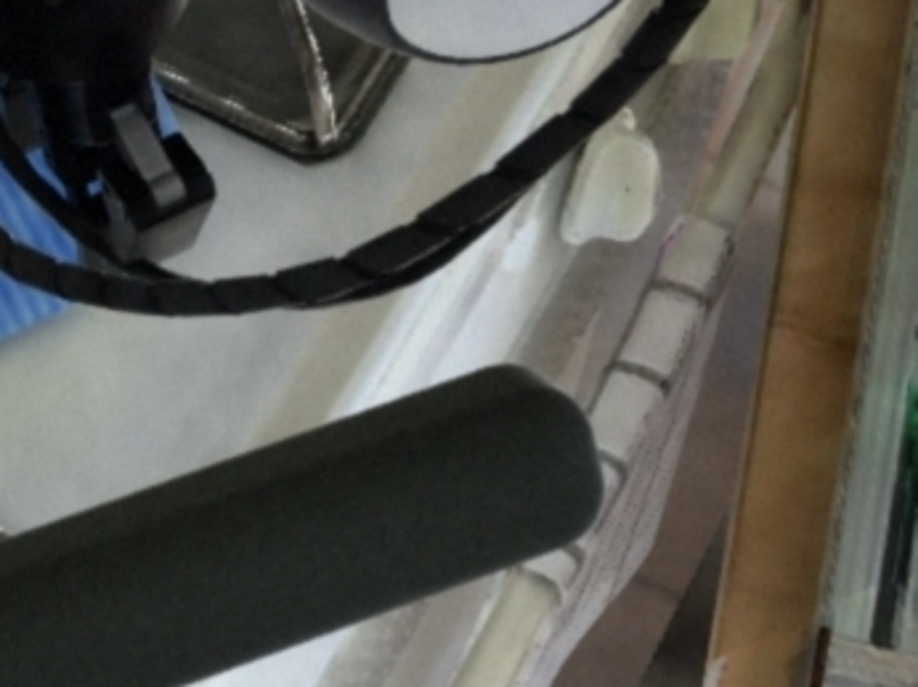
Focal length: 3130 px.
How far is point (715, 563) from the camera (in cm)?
188.4
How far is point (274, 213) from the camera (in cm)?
107.5
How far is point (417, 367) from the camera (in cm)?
107.4
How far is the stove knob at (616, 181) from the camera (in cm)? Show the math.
Real size ≈ 4.6 cm
Edge pixels: (603, 235), (633, 114)
Apparent size = sqrt((633 - 603)^2 + (235 - 114)^2) = 125 px
Depth = focal length * real size / apparent size = 3130 * 4.6 / 125 = 115.2 cm
